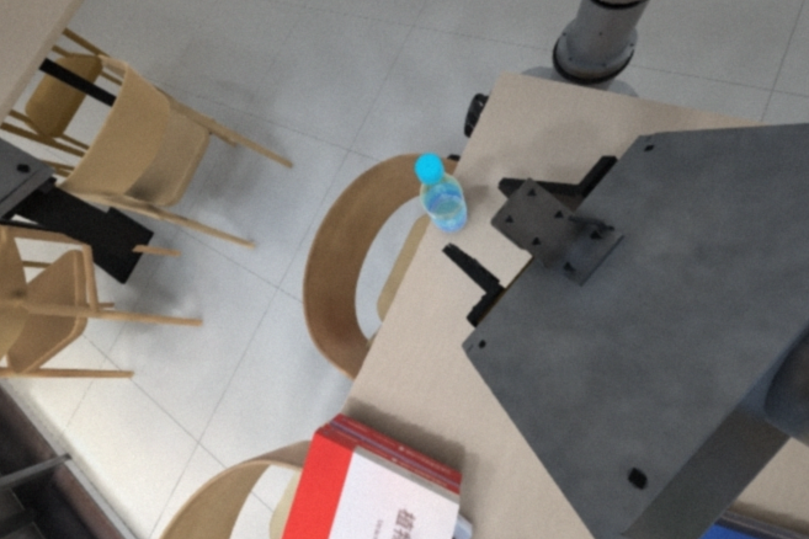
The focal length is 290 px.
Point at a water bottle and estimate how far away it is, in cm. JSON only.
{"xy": [442, 198], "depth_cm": 35.7}
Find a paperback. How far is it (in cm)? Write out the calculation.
Position in the image: (328, 427)
Edges: (325, 425), (459, 491)
Apparent span = sqrt((459 - 325)**2 + (491 - 425)**2) = 149 px
True span ~ 20.7 cm
Distance from the camera = focal length * true span / apparent span = 290 * 20.7 / 149 = 40.3 cm
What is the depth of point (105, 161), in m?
0.877
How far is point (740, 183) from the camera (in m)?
0.098
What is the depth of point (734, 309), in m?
0.080
